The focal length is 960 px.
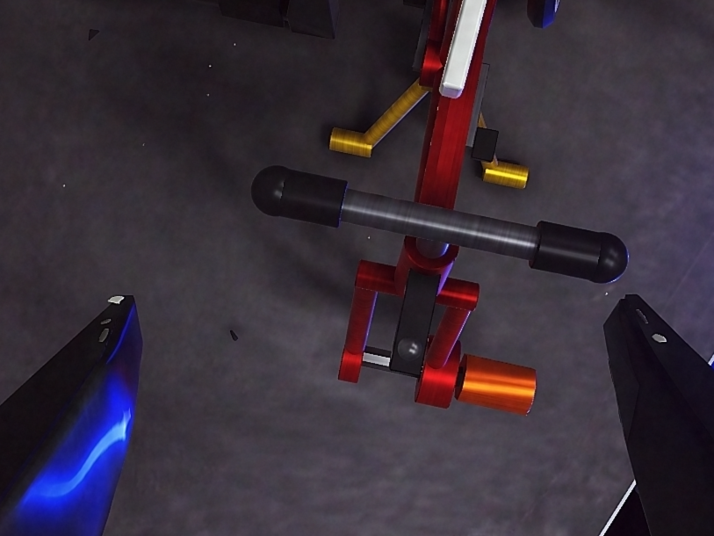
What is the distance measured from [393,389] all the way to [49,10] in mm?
183

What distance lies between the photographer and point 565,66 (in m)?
0.34

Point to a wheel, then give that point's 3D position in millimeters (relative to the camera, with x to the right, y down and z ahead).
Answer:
(544,8), at (55, -76, 279)

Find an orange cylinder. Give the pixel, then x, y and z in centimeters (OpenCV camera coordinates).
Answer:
(512, 396), at (4.6, 3.8, 28.3)

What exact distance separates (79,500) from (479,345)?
0.23 m

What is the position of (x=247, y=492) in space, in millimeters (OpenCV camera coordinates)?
(-39, 80, 342)

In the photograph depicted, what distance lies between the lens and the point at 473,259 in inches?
13.41

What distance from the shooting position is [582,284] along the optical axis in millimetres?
340

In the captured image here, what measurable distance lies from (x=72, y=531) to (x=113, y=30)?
250 millimetres

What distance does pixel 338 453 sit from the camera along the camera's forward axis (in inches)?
13.46

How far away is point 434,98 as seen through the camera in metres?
0.28

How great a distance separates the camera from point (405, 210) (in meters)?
0.19

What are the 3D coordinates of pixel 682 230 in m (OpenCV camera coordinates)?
(0.116, -0.013, 0.339)

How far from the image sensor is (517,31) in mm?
340

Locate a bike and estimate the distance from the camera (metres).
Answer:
[321, 200], 0.191 metres

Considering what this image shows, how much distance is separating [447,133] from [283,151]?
13.0 centimetres

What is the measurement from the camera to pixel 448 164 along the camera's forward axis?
21.9 cm

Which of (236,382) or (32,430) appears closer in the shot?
(32,430)

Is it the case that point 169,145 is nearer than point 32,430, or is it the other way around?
point 32,430
